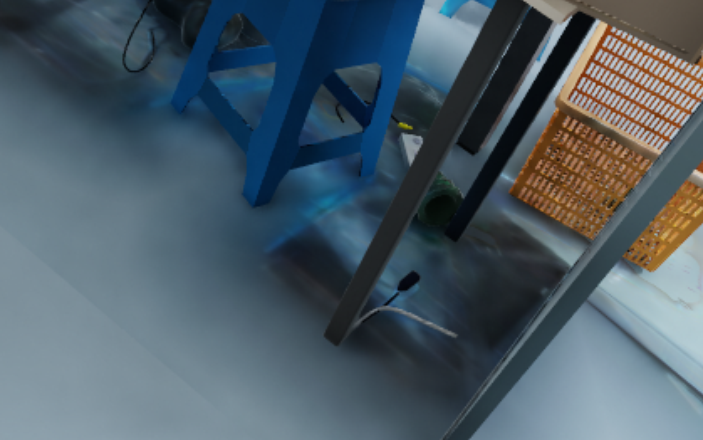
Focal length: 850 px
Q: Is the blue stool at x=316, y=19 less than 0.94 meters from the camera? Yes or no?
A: No
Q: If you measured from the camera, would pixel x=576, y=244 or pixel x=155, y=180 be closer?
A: pixel x=155, y=180
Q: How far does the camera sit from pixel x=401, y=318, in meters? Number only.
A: 1.54
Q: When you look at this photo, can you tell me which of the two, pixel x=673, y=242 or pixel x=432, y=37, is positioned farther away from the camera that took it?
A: pixel x=432, y=37
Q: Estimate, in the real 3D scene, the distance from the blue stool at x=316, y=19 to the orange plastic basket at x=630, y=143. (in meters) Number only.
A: 0.70
